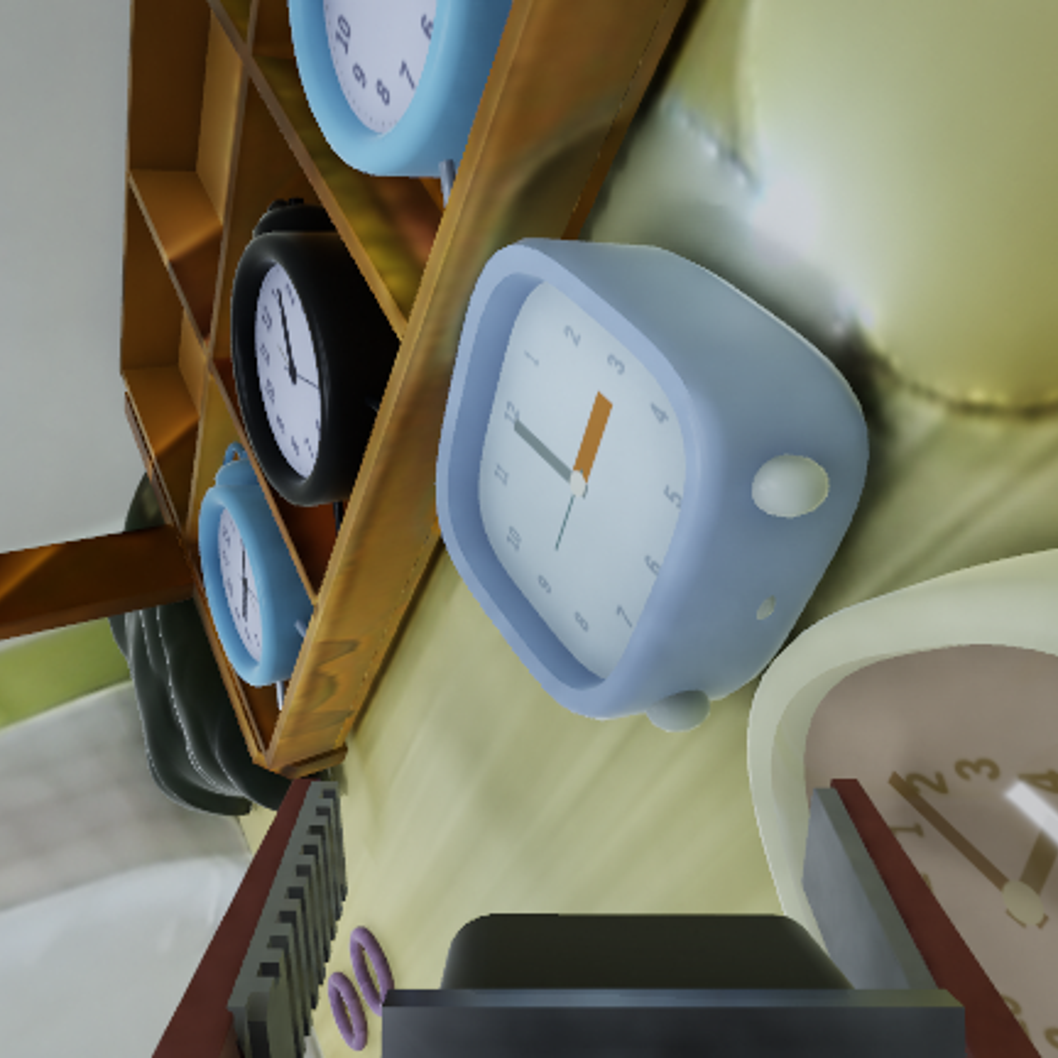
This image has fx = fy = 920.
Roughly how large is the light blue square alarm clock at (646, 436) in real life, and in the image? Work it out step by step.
Real size ~ 9.4 cm
Endpoints: (529, 672), (724, 280)
Apparent size = sqrt((724 - 529)**2 + (672 - 280)**2) = 438 px
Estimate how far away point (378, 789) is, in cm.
41.9
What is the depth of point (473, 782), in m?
0.337
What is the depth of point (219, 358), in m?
0.377
